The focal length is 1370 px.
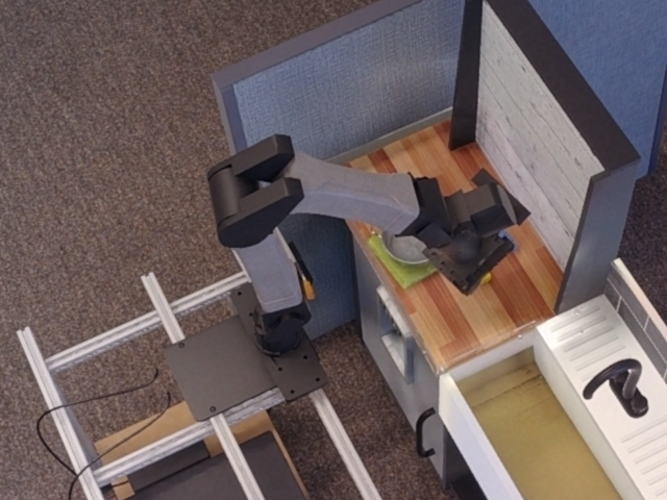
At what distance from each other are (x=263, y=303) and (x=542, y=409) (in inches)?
19.22

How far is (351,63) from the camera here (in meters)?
2.04

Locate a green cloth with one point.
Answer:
(402, 276)

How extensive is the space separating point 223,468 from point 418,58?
0.69 metres

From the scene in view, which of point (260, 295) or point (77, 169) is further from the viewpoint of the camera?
point (77, 169)

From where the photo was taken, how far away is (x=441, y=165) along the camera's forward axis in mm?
2158

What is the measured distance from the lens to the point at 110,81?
293.7cm

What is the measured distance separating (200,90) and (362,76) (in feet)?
2.94

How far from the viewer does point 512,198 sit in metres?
1.86

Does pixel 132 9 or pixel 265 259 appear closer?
pixel 265 259

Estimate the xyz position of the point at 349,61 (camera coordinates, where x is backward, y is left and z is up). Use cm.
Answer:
(-203.8, -2.4, 27.8)

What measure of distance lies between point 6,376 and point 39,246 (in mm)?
283

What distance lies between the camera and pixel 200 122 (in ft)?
9.42

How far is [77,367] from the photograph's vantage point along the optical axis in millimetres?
2606

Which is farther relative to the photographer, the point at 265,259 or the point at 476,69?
the point at 476,69

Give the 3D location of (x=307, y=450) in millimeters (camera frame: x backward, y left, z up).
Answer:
(-2492, 46, -365)

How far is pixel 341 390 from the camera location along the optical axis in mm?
2548

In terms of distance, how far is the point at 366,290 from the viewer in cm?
232.7
